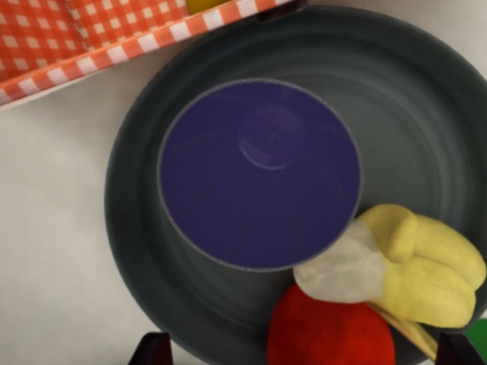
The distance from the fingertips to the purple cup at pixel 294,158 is 10.1 centimeters.
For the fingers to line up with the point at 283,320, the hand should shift 0.6 centimeters left.
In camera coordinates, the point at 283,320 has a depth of 17.4 centimeters.
